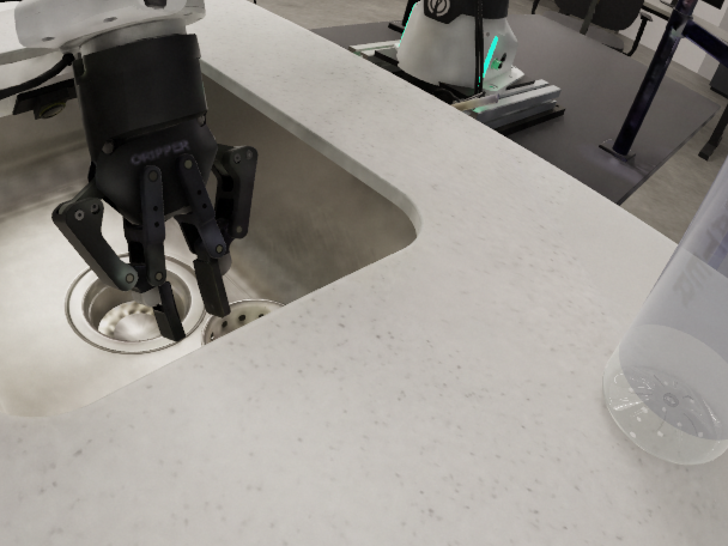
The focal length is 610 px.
* **depth separation point (101, 295) to point (625, 174):** 360 millimeters
* **depth separation point (430, 384) to point (189, 65):** 64 millimeters
* **depth separation point (565, 304) to point (495, 168):** 112 millimeters
* **point (630, 271) depth (from camera):** 355 millimeters
* **range point (495, 168) to point (101, 295):** 334 millimeters
* **point-to-point distance point (565, 304)–point (430, 384):** 106 millimeters
